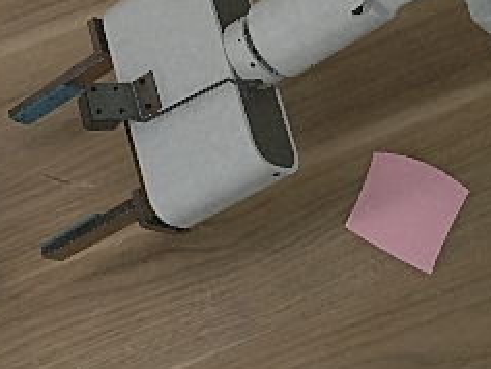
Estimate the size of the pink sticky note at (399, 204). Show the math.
True size ~ 7.0 cm
Edge pixels: (362, 187), (449, 228)
Apparent size = sqrt((449 - 362)**2 + (228 - 187)**2) = 96 px
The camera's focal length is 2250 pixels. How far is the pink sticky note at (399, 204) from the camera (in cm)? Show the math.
Depth = focal length * true size / apparent size = 2250 * 7.0 / 96 = 164.1 cm
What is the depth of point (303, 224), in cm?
166.8
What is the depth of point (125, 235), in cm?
166.0
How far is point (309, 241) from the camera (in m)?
1.662
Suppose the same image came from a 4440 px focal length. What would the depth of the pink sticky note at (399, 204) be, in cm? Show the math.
Depth = focal length * true size / apparent size = 4440 * 7.0 / 96 = 323.8 cm
